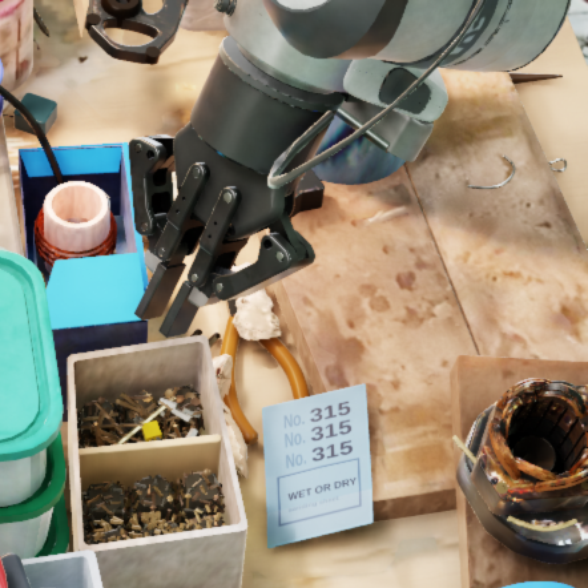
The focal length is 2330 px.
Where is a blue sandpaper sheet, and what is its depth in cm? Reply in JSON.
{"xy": [301, 441], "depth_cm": 146.5}
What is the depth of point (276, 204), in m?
1.325
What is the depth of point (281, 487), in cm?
145.3
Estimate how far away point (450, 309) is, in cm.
152.6
